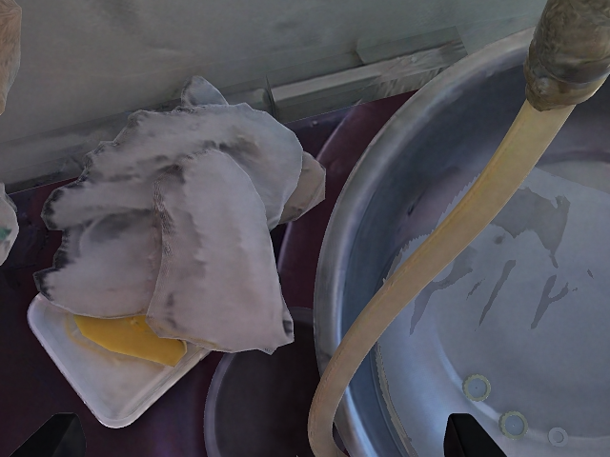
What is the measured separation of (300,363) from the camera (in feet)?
1.36

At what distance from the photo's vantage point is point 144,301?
1.221 ft

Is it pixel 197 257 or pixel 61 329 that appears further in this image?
pixel 61 329

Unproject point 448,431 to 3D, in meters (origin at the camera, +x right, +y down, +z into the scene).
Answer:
(0.028, 0.039, 0.109)

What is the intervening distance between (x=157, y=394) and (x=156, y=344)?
32mm

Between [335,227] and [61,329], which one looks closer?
[335,227]

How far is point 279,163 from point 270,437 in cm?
19.1

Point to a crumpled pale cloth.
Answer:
[201,193]

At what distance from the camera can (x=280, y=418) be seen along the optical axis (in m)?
0.40

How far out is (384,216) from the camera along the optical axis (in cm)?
39.4

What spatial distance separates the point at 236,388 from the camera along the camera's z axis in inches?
14.89

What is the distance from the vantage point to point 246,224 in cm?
34.5

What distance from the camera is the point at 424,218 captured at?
0.43 meters

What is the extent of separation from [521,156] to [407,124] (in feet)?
0.43

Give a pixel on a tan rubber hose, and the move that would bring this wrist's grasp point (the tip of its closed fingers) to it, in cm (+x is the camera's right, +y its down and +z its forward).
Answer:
[344,365], offset (3.0, 3.5, 19.8)

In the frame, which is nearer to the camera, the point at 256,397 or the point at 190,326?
the point at 190,326

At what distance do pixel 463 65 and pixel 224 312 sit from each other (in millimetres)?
205

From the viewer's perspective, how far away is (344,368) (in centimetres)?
31.1

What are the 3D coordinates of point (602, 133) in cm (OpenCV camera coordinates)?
(21.3, -6.8, 40.6)
